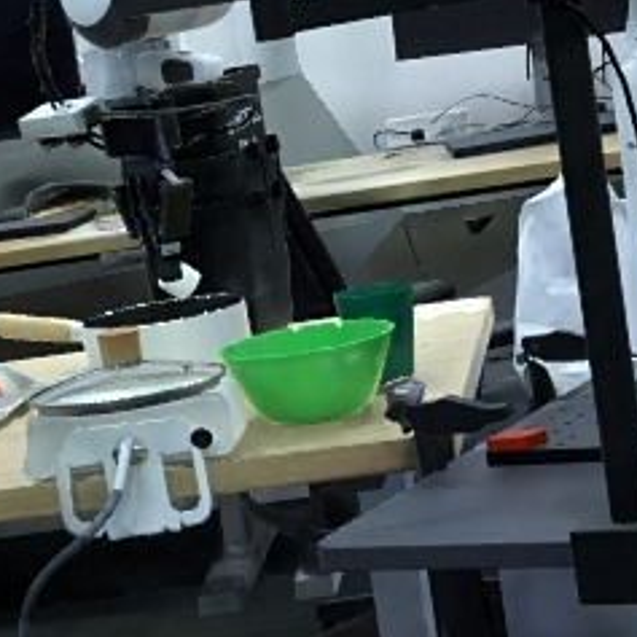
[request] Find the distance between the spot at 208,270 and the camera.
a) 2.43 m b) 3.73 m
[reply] a)
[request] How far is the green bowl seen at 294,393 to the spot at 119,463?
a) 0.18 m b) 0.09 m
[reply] a)
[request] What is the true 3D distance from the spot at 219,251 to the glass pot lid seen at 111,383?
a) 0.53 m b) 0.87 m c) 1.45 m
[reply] a)
